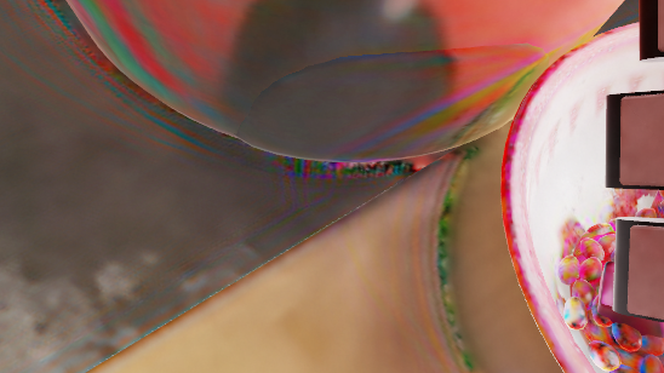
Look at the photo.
Input: how far away is the spot at (551, 26) from the camera in this shot
Output: ~194 mm
Input: how far away is the spot at (296, 325) from the camera in this shot
Output: ~209 mm
Input: how far away is the spot at (600, 267) from the camera in this shot
Output: ~203 mm
Input: how far away is the spot at (492, 320) from the camera in this shot
Output: ~216 mm
Input: how far away is the spot at (378, 80) from the camera in this shot
Output: ~192 mm
Input: how far away is the spot at (531, 320) from the camera in this shot
Output: ~217 mm
Input: Guess how far the spot at (635, 127) is from the lens.
Output: ~168 mm
